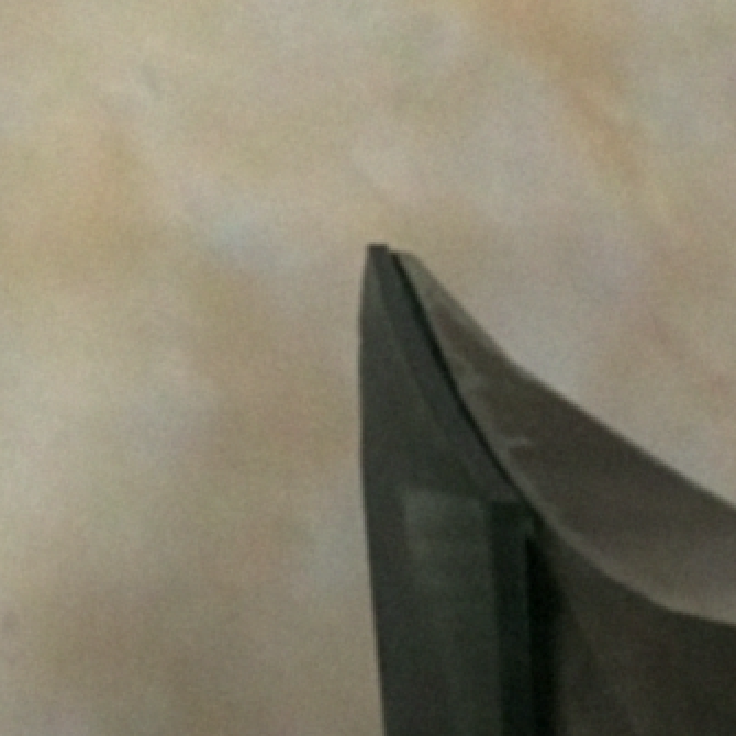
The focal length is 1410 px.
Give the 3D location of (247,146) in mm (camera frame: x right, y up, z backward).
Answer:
(-18, 34, -214)

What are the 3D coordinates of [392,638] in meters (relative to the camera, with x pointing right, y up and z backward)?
(0.002, -0.025, -0.132)

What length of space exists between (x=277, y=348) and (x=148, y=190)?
3.1 centimetres

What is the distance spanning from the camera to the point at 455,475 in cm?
9.9

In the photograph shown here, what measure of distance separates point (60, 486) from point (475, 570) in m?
0.118

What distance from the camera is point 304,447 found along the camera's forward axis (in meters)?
0.206

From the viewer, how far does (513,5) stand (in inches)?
8.76

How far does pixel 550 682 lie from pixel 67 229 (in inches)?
5.41

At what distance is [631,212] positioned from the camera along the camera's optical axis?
0.715 ft

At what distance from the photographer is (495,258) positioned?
214 mm

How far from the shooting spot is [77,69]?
21.3 centimetres

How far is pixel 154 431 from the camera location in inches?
8.02

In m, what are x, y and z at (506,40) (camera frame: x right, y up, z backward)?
(0.021, 0.051, -0.221)

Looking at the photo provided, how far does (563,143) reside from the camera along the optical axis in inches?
8.62

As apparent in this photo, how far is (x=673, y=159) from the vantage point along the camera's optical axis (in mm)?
220
